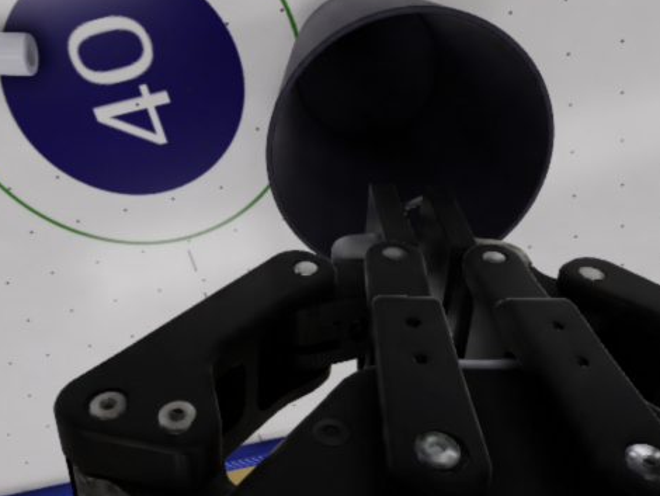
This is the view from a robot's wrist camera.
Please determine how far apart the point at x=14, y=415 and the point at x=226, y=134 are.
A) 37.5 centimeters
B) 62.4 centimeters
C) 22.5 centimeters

C

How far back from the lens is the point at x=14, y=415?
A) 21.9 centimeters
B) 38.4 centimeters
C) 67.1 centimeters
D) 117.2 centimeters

B

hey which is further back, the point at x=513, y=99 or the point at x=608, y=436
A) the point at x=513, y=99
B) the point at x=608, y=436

A

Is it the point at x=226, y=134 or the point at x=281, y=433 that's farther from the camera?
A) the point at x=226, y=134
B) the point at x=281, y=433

B

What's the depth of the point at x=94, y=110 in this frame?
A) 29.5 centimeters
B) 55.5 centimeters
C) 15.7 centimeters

A

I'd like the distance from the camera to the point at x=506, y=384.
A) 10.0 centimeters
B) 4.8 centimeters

A

